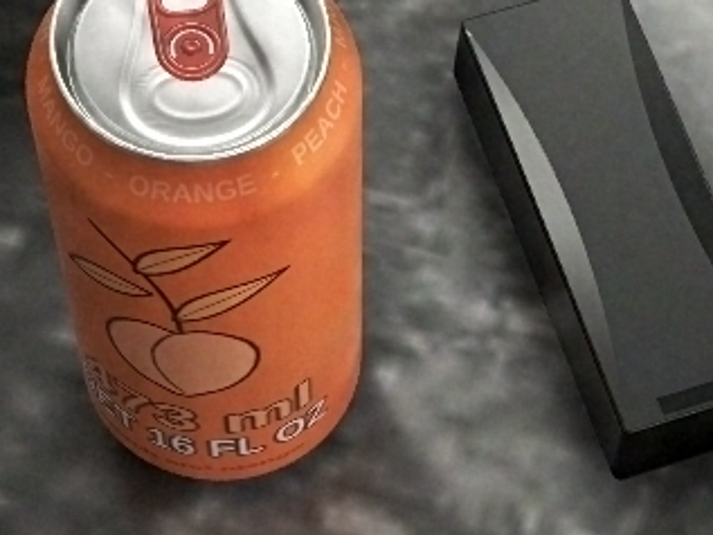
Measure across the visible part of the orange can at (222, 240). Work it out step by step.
True span ≈ 6.4 cm
Opposite edges: (56, 240), (361, 240)
Span in the image = 361 - 56 = 305 px
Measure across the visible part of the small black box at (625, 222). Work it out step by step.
True span ≈ 4.9 cm
Opposite edges: (528, 261), (710, 189)
Span in the image = √((710 - 528)² + (261 - 189)²) = 196 px
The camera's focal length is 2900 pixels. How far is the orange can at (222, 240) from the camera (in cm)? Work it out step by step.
Depth = focal length · true span / span in the image = 2900 · 6.4 / 305 = 60.9 cm
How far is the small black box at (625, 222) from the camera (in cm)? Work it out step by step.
Depth = focal length · true span / span in the image = 2900 · 4.9 / 196 = 72.5 cm
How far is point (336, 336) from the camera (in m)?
0.65
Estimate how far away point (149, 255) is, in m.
0.58
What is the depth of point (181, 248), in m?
0.57
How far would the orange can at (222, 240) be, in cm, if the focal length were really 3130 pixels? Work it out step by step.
Depth = focal length · true span / span in the image = 3130 · 6.4 / 305 = 65.7 cm
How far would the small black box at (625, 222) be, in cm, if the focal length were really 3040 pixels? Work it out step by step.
Depth = focal length · true span / span in the image = 3040 · 4.9 / 196 = 76.0 cm
